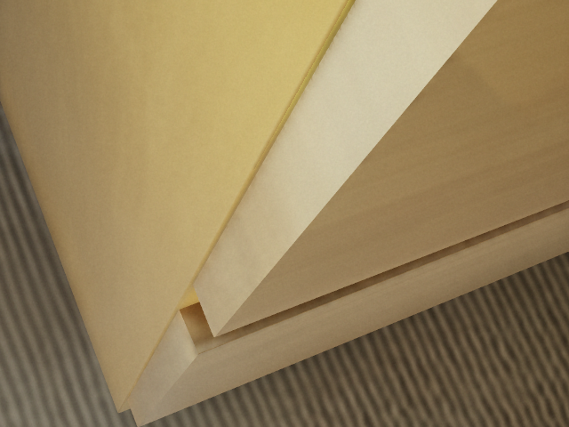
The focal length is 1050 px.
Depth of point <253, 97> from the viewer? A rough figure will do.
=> About 0.15 metres
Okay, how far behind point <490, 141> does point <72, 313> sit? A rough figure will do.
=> About 0.37 metres
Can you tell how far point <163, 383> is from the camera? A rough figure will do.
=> About 0.34 metres
